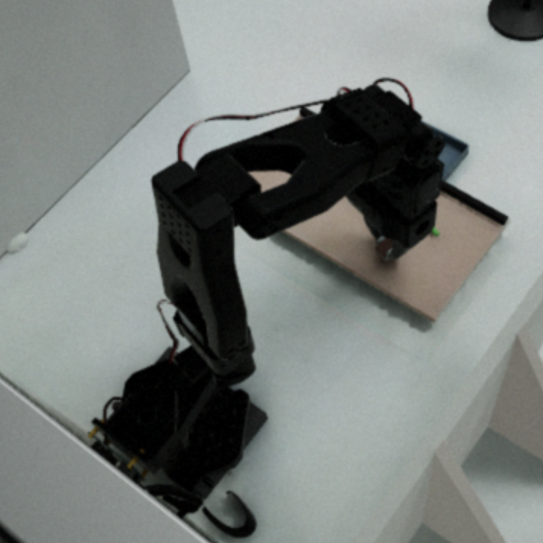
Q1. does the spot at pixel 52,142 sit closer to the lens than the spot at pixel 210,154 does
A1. no

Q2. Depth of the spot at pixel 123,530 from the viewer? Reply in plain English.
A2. Looks like 0.294 m.

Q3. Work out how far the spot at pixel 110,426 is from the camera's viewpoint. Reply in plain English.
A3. 0.596 m or so.

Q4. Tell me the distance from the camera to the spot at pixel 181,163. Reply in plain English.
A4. About 0.480 m from the camera.

